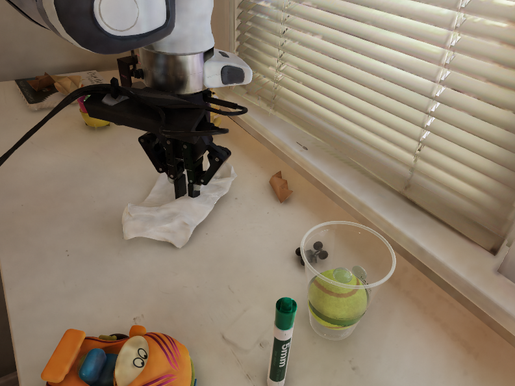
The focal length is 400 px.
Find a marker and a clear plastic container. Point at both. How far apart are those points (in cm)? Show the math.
Marker: at (280, 355), depth ≈ 35.0 cm
Clear plastic container: at (348, 244), depth ≈ 44.5 cm
Gap in the image plane ≈ 11.3 cm
Depth gap = 44.5 - 35.0 = 9.5 cm
Total distance = sqrt(gap in the image plane^2 + depth gap^2) = sqrt(11.3^2 + 9.5^2) = 14.8 cm
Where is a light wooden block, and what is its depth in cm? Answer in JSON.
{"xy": [61, 86], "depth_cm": 85.2}
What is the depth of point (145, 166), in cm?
69.3
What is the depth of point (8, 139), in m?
0.727
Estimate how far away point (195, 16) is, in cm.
42.7
